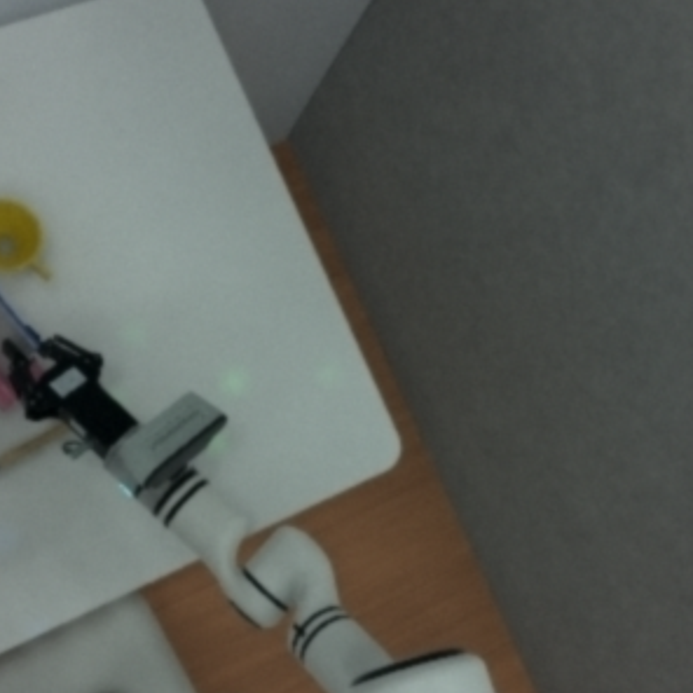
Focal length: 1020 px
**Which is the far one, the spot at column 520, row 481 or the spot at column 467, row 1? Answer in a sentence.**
Between the spot at column 520, row 481 and the spot at column 467, row 1, the one lying at greater depth is the spot at column 520, row 481.

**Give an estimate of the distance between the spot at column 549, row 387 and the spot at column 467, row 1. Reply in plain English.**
Straight-line distance, the spot at column 549, row 387 to the spot at column 467, row 1: 0.54 m.

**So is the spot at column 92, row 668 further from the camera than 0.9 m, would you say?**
Yes.

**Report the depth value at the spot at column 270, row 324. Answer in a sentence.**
The distance from the camera to the spot at column 270, row 324 comes out to 1.13 m.

